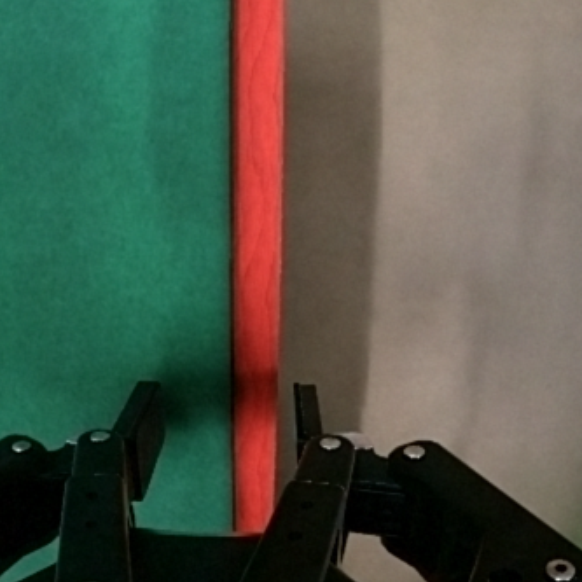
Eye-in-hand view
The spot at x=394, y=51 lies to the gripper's right.
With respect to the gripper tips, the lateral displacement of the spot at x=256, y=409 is 0.8 cm right.
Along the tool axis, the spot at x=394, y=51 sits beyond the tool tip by 8.1 cm.
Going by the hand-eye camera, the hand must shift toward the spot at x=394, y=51 up.
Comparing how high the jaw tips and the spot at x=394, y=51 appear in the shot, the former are lower.
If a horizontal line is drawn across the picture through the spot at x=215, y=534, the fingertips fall above it.
